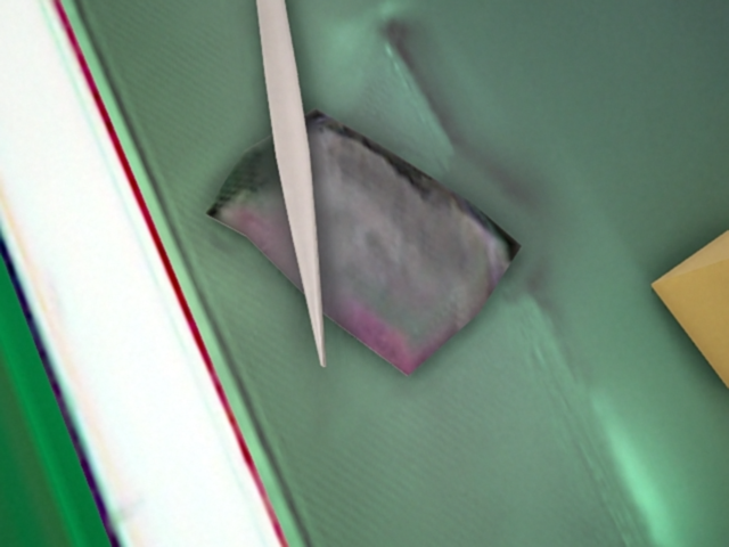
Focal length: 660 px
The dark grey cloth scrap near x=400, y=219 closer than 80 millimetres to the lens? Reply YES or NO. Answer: NO.
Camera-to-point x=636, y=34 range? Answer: 210 millimetres.
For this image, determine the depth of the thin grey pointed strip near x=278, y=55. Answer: 197 millimetres.
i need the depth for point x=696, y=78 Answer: 208 millimetres.
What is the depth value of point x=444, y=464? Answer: 185 millimetres.
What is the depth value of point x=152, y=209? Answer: 194 millimetres.
